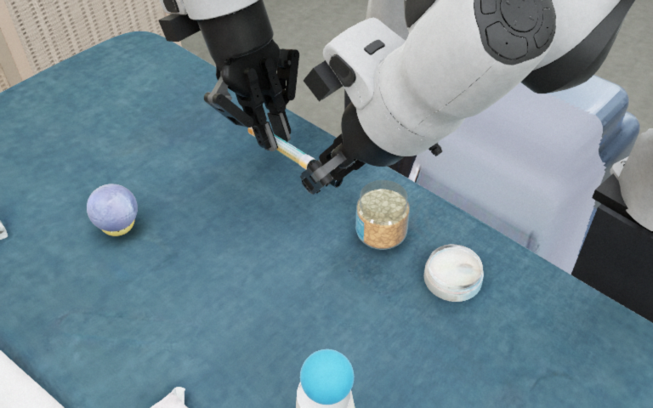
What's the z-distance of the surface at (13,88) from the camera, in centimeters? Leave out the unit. 112.6
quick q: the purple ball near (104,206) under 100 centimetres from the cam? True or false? True
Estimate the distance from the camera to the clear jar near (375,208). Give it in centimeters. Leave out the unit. 84.3
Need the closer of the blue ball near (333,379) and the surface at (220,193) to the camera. blue ball near (333,379)
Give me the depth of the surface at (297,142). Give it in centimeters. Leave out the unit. 101.6
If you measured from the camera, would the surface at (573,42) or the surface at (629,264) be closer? surface at (573,42)
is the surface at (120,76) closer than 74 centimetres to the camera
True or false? False
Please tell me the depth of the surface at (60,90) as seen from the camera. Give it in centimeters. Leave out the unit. 112.0
